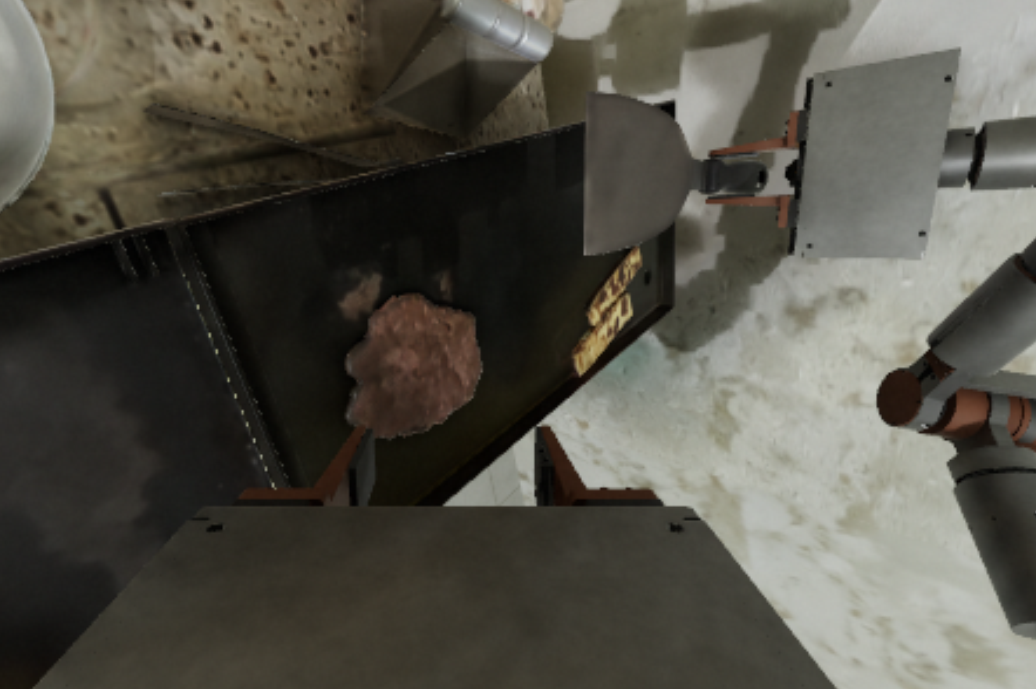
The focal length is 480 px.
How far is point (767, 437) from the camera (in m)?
1.12
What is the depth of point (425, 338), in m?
0.39
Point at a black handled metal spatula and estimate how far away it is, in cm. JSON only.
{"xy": [636, 148], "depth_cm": 37.7}
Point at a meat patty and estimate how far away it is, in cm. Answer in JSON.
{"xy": [399, 355], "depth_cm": 37.5}
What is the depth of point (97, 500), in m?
0.25
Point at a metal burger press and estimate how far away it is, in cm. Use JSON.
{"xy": [467, 36], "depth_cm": 47.7}
